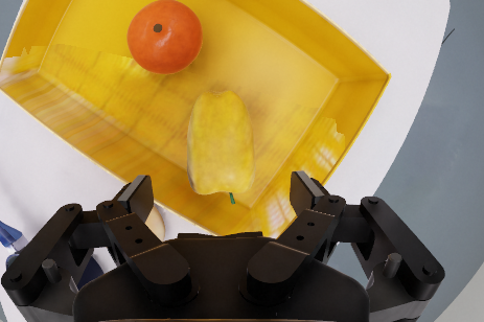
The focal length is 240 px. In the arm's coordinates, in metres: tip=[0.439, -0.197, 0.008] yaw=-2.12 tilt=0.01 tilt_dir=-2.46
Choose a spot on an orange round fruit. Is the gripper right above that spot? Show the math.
Orange round fruit: at (180, 31)
Going straight down, the gripper lands at: (220, 154)
Gap right in the picture: about -0.031 m
Gap up in the picture: about 0.106 m
Picture right, in the arm's axes = (cos(yaw), sin(yaw)) = (cos(-2.12), sin(-2.12)) = (-0.522, -0.853)
Picture up, in the arm's axes = (-sin(yaw), cos(yaw)) = (0.853, -0.522)
Move = gap right * picture right + gap up * picture up = -0.031 * (-0.522, -0.853) + 0.106 * (0.853, -0.522) = (0.107, -0.029) m
Goal = tip + move = (0.439, -0.197) + (0.107, -0.029) = (0.546, -0.226) m
Distance to move = sqrt(0.107^2 + (-0.029)^2) = 0.111 m
Lined up (within 0.02 m)? 0.111 >= 0.02, so no
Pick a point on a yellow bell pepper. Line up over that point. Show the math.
Yellow bell pepper: at (222, 146)
Going straight down, the gripper lands at: (220, 154)
Gap right in the picture: about 0.002 m
Gap up in the picture: about 0.007 m
Picture right, in the arm's axes = (cos(yaw), sin(yaw)) = (cos(-2.12), sin(-2.12)) = (-0.522, -0.853)
Picture up, in the arm's axes = (-sin(yaw), cos(yaw)) = (0.853, -0.522)
Move = gap right * picture right + gap up * picture up = 0.002 * (-0.522, -0.853) + 0.007 * (0.853, -0.522) = (0.005, -0.005) m
Goal = tip + move = (0.439, -0.197) + (0.005, -0.005) = (0.444, -0.202) m
Distance to move = sqrt(0.005^2 + (-0.005)^2) = 0.007 m
Already lined up (within 0.02 m)? 0.007 < 0.02, so yes
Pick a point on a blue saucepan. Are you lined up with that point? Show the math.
Blue saucepan: at (15, 243)
Going straight down, the gripper lands at: (220, 154)
Gap right in the picture: about -0.311 m
Gap up in the picture: about -0.142 m
Picture right, in the arm's axes = (cos(yaw), sin(yaw)) = (cos(-2.12), sin(-2.12)) = (-0.522, -0.853)
Picture up, in the arm's axes = (-sin(yaw), cos(yaw)) = (0.853, -0.522)
Move = gap right * picture right + gap up * picture up = -0.311 * (-0.522, -0.853) + (-0.142) * (0.853, -0.522) = (0.041, 0.339) m
Goal = tip + move = (0.439, -0.197) + (0.041, 0.339) = (0.480, 0.142) m
Distance to move = sqrt(0.041^2 + 0.339^2) = 0.341 m
Lined up (within 0.02 m)? 0.341 >= 0.02, so no
